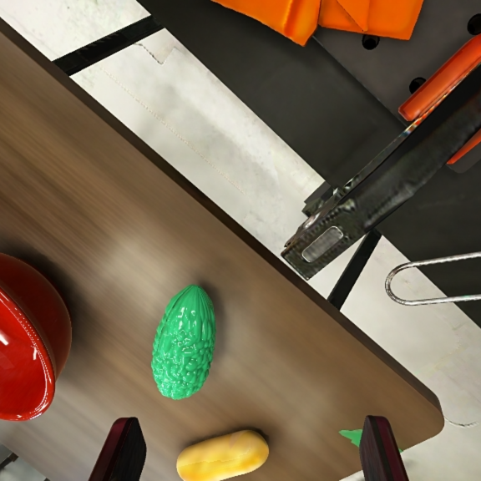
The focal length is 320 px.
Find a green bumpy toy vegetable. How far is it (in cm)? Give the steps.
Pixel: (189, 311)
Endpoints: (155, 337), (213, 346)
Span in pixels = √((213 - 155)² + (346 - 337)²) = 59 px
True span ≈ 4.0 cm
Distance = focal length × true span / span in pixels = 320 × 4.0 / 59 = 21.7 cm
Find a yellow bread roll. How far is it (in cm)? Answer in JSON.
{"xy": [218, 467], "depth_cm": 27.1}
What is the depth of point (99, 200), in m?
0.23
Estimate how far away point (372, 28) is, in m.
0.12
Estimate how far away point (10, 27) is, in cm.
20.9
